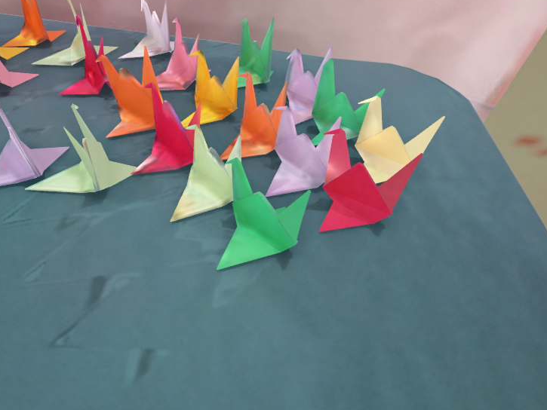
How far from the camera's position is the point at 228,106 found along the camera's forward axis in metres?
0.225

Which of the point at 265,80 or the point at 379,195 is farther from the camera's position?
the point at 265,80

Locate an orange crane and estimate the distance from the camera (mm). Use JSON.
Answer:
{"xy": [133, 118], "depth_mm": 215}

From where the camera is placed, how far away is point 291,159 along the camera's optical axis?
7.88 inches

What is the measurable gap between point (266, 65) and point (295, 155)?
0.304 feet

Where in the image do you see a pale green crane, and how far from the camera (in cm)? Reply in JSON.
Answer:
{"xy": [217, 193], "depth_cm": 18.2}

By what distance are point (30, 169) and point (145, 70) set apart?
85 mm

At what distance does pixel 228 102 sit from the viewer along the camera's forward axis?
223 millimetres

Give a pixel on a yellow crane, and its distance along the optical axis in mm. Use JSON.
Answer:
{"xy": [216, 108], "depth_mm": 228}

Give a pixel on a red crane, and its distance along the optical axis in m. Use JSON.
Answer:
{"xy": [177, 154], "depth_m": 0.196}

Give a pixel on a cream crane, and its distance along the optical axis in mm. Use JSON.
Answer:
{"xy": [388, 149], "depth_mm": 203}

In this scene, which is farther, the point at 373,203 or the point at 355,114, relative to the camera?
the point at 355,114

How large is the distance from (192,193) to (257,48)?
13.2 centimetres

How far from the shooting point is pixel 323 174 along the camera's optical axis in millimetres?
193

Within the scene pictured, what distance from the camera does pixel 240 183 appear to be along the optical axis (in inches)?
6.15

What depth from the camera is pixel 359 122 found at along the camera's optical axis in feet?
0.709

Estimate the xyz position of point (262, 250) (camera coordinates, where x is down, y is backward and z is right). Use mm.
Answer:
(23, -165, -5)

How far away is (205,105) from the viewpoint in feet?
0.756

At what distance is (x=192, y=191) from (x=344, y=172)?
0.281ft

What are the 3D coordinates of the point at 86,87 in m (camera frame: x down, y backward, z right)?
(-0.085, -0.231, -0.134)

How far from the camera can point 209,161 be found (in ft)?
0.582

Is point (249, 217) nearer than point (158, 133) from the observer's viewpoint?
Yes
